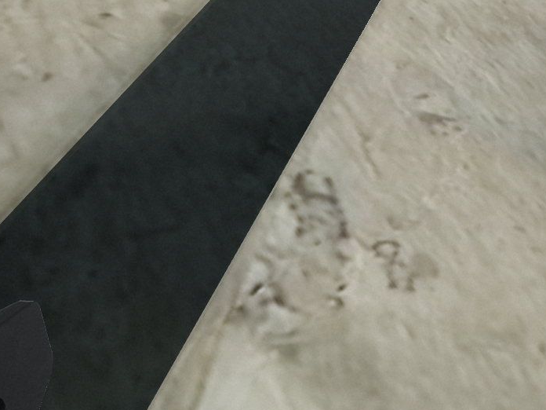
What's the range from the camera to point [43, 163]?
23.9 centimetres.
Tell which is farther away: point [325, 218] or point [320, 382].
Point [325, 218].
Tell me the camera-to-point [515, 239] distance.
25.4 centimetres.
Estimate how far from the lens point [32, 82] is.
26.2 centimetres.
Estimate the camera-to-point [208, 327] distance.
21.1 centimetres.
